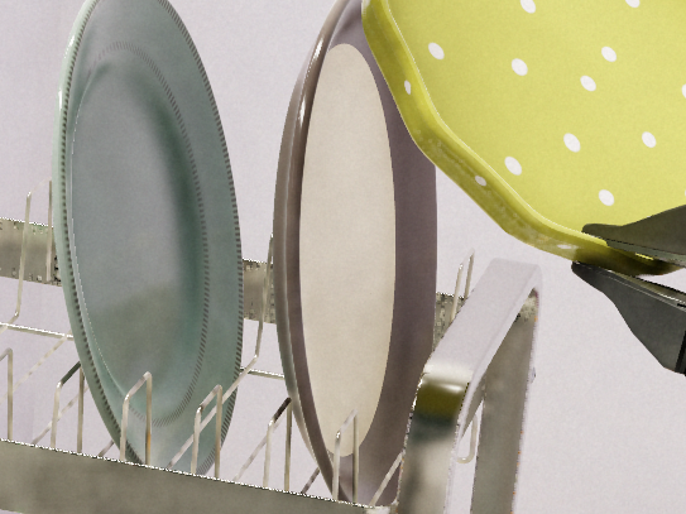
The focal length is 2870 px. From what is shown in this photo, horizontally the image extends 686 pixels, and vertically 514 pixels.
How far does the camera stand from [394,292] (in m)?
1.275

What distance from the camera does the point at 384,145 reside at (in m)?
1.259

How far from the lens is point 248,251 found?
1.766 metres

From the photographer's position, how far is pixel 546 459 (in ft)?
5.530

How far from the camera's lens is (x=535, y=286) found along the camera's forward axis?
4.058 ft

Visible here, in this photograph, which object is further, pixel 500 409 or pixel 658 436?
pixel 658 436

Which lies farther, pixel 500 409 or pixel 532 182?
pixel 500 409

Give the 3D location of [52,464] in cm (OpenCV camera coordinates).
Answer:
(-11.3, 8.0, 111.6)

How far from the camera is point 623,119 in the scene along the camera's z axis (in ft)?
3.537

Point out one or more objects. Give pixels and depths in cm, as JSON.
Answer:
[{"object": "silver dish rack", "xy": [28, 479], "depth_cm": 112.1}]

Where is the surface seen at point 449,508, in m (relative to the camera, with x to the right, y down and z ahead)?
(0.040, 0.096, 1.092)

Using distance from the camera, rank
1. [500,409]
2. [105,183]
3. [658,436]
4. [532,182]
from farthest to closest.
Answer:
[658,436] > [500,409] > [105,183] > [532,182]

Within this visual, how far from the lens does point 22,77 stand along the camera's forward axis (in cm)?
178.4

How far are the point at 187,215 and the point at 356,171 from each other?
0.321 ft

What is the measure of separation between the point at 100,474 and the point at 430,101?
0.713 feet

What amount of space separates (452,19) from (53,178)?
0.172 metres

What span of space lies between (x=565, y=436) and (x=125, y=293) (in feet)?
1.720

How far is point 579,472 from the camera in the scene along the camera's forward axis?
5.497ft
